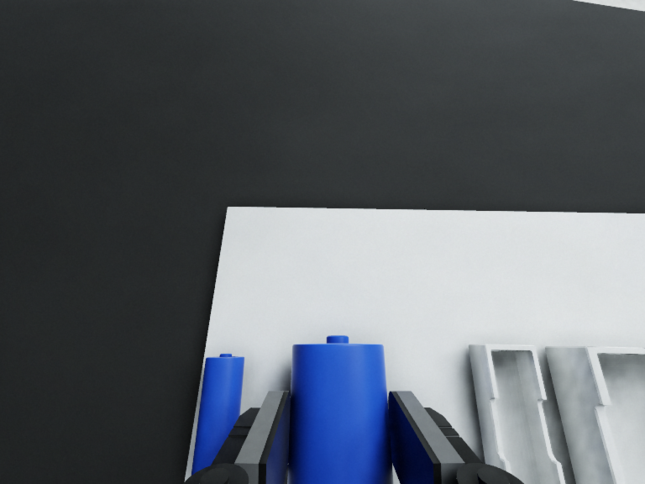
Need the closer of the spot at pixel (558,253) and the large blue cylinder seen at (354,414) to the camera. Use a full sentence.
Out of the spot at pixel (558,253) and the large blue cylinder seen at (354,414), closest to the camera is the large blue cylinder seen at (354,414).
Compared with the spot at pixel (529,304), is the spot at pixel (495,62) closer to the camera? True or false?
False.
The spot at pixel (572,244) or the spot at pixel (368,108): which one is farther away from the camera? Use a full sentence.
From the camera's viewpoint, the farther of the spot at pixel (572,244) and the spot at pixel (368,108) is the spot at pixel (368,108).
What's the 3D distance the large blue cylinder seen at (354,414) to the spot at pixel (368,108)? Use a full sentence.
The spot at pixel (368,108) lies at a distance from the large blue cylinder seen at (354,414) of about 6.3 inches.
What's the z-distance of the spot at pixel (1,294) from the camera? Use a full sentence.
The range from the camera to the spot at pixel (1,294) is 5.3 inches.
What depth would a depth sensor at the camera report for the spot at pixel (143,295)? Use a full sentence.
The spot at pixel (143,295) sits 5.3 inches from the camera.
